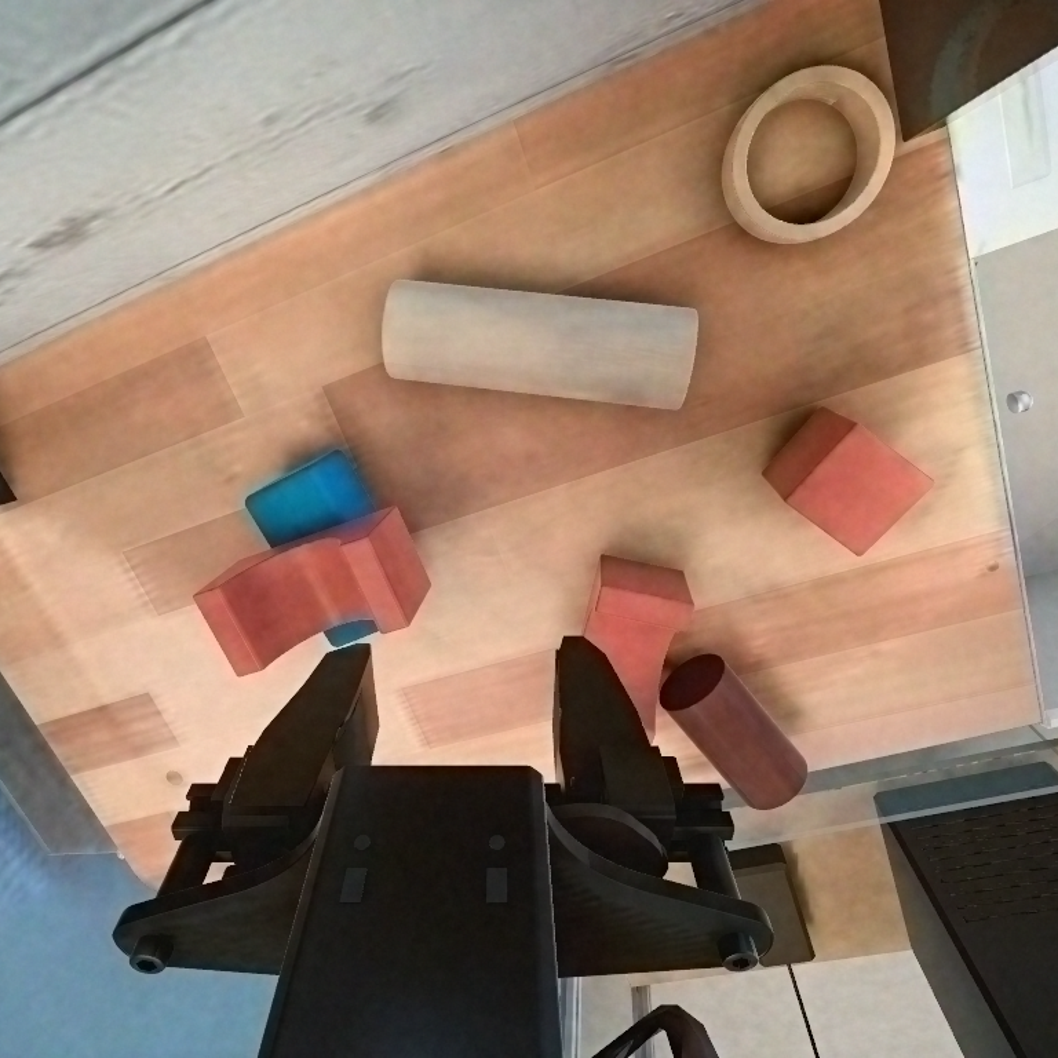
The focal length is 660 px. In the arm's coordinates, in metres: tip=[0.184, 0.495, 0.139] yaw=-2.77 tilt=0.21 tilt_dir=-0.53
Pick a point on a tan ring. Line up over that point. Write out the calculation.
Tan ring: pixel (879, 135)
Going straight down, the gripper lands at: (505, 544)
Offset right in the picture ≈ 0.098 m
Offset up in the picture ≈ 0.124 m
Picture right, in the arm's axes = (cos(yaw), sin(yaw)) = (cos(-2.77), sin(-2.77)) = (-0.932, -0.363)
Picture up, in the arm's axes = (-sin(yaw), cos(yaw)) = (0.363, -0.932)
Move = offset right * picture right + offset up * picture up = 0.098 * (-0.932, -0.363) + 0.124 * (0.363, -0.932) = (-0.046, -0.151) m
Goal = tip + move = (0.184, 0.495) + (-0.046, -0.151) = (0.138, 0.344) m
Distance to move = sqrt((-0.046)^2 + (-0.151)^2) = 0.158 m
Lined up already (within 0.02 m)? 0.158 >= 0.02, so no
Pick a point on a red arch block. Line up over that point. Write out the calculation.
Red arch block: pixel (274, 610)
Going straight down, the gripper lands at: (505, 544)
Offset right in the picture ≈ -0.068 m
Offset up in the picture ≈ -0.008 m
Picture right, in the arm's axes = (cos(yaw), sin(yaw)) = (cos(-2.77), sin(-2.77)) = (-0.932, -0.363)
Picture up, in the arm's axes = (-sin(yaw), cos(yaw)) = (0.363, -0.932)
Move = offset right * picture right + offset up * picture up = -0.068 * (-0.932, -0.363) + (-0.008) * (0.363, -0.932) = (0.060, 0.032) m
Goal = tip + move = (0.184, 0.495) + (0.060, 0.032) = (0.244, 0.527) m
Distance to move = sqrt(0.060^2 + 0.032^2) = 0.068 m
Lined up already (within 0.02 m)? 0.068 >= 0.02, so no
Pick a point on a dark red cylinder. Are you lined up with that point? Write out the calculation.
Dark red cylinder: pixel (729, 737)
Going straight down, the gripper lands at: (505, 544)
Offset right in the picture ≈ 0.079 m
Offset up in the picture ≈ -0.056 m
Picture right, in the arm's axes = (cos(yaw), sin(yaw)) = (cos(-2.77), sin(-2.77)) = (-0.932, -0.363)
Picture up, in the arm's axes = (-sin(yaw), cos(yaw)) = (0.363, -0.932)
Move = offset right * picture right + offset up * picture up = 0.079 * (-0.932, -0.363) + (-0.056) * (0.363, -0.932) = (-0.094, 0.024) m
Goal = tip + move = (0.184, 0.495) + (-0.094, 0.024) = (0.090, 0.519) m
Distance to move = sqrt((-0.094)^2 + 0.024^2) = 0.097 m
Lined up (within 0.02 m)? 0.097 >= 0.02, so no
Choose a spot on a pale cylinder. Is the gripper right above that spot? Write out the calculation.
Pale cylinder: pixel (463, 338)
Going straight down, the gripper lands at: (505, 544)
Offset right in the picture ≈ -0.009 m
Offset up in the picture ≈ 0.073 m
Picture right, in the arm's axes = (cos(yaw), sin(yaw)) = (cos(-2.77), sin(-2.77)) = (-0.932, -0.363)
Picture up, in the arm's axes = (-sin(yaw), cos(yaw)) = (0.363, -0.932)
Move = offset right * picture right + offset up * picture up = -0.009 * (-0.932, -0.363) + 0.073 * (0.363, -0.932) = (0.035, -0.065) m
Goal = tip + move = (0.184, 0.495) + (0.035, -0.065) = (0.219, 0.430) m
Distance to move = sqrt(0.035^2 + (-0.065)^2) = 0.074 m
Lined up (within 0.02 m)? 0.074 >= 0.02, so no
